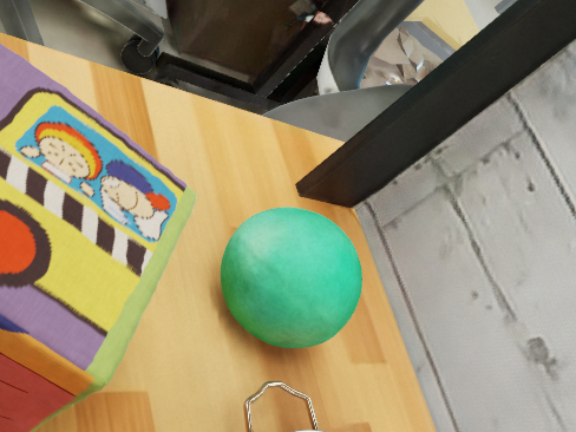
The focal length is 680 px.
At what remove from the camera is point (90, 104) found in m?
0.327

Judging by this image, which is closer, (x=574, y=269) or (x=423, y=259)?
(x=574, y=269)

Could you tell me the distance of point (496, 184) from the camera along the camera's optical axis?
357mm

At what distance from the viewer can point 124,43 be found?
1.340 meters

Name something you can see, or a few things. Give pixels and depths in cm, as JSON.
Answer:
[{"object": "green ball", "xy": [302, 275], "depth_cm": 27.3}]

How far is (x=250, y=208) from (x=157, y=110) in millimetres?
71

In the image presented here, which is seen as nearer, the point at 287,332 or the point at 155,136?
the point at 287,332

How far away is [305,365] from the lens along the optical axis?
12.73 inches

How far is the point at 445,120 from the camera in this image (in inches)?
14.55

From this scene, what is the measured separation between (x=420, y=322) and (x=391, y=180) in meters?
0.088

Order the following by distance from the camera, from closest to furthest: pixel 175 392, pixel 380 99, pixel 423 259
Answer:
1. pixel 175 392
2. pixel 423 259
3. pixel 380 99

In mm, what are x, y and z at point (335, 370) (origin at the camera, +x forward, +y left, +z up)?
(335, -24, -77)

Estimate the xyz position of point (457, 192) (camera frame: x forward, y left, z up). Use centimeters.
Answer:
(37.4, -9.4, 1.3)

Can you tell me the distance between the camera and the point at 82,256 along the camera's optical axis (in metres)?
0.176

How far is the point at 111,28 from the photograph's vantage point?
133.8cm

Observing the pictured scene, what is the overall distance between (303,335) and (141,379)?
6.8 centimetres

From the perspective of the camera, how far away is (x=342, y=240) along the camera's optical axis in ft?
0.947

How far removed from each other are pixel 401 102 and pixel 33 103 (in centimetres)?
21.0
